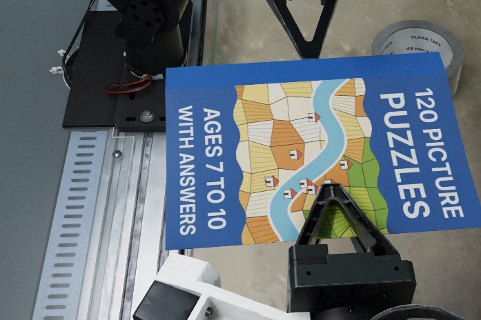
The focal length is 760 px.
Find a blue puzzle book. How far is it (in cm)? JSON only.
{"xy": [227, 169], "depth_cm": 48.7}
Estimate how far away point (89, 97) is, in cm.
83.6
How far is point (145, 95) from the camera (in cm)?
82.7
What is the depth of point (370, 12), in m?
0.93
